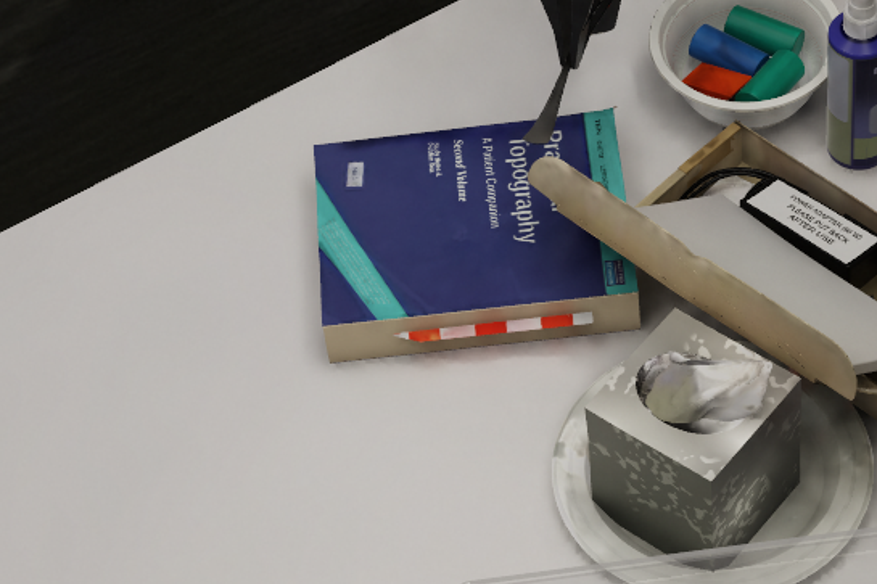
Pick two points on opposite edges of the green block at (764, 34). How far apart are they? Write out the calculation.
Physical size ≈ 6.4 cm
Edge pixels: (727, 20), (801, 48)
Apparent size = √((801 - 727)² + (48 - 20)²) = 79 px
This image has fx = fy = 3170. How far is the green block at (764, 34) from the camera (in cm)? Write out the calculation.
Depth = focal length × physical size / apparent size = 3170 × 6.4 / 79 = 256.8 cm
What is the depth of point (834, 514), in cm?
229.3
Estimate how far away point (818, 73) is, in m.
2.509
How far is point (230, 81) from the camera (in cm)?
368.7
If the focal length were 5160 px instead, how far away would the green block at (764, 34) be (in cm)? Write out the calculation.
Depth = focal length × physical size / apparent size = 5160 × 6.4 / 79 = 418.0 cm
